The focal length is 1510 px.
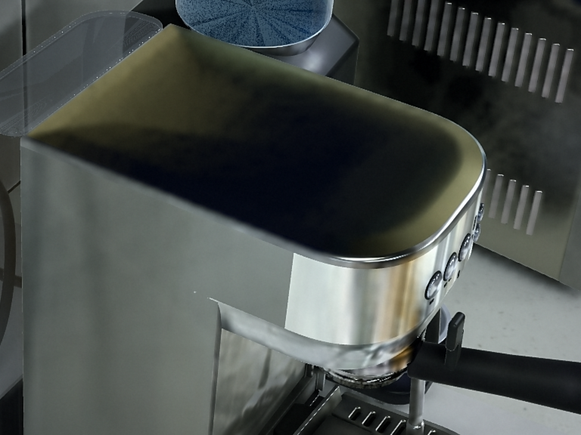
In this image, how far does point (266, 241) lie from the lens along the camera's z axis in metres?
0.817

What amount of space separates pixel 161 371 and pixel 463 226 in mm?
204

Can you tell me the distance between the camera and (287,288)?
827 millimetres

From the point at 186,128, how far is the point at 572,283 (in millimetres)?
483

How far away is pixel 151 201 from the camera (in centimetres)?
84.4

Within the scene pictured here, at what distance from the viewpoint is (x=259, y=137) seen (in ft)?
2.878

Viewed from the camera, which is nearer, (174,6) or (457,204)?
(457,204)

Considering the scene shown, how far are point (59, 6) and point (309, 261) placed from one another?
564 millimetres

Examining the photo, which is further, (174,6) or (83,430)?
(174,6)

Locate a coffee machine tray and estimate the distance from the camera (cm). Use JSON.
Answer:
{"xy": [330, 405], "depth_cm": 106.7}

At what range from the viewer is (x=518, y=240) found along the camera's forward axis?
1258 mm

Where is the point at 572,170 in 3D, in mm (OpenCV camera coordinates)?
(223, -37, 1194)

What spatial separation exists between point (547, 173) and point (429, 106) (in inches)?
4.44

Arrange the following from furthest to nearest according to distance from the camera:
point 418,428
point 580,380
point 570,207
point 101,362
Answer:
point 570,207
point 418,428
point 101,362
point 580,380

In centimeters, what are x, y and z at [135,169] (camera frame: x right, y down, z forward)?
(-8.8, -2.7, 84.9)

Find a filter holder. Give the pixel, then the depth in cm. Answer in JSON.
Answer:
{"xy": [484, 374], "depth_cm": 88.8}

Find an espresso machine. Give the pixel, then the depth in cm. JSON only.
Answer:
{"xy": [122, 205], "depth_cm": 85.7}

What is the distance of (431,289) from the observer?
0.842 meters

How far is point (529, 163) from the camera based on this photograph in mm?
1215

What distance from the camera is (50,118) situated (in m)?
0.885
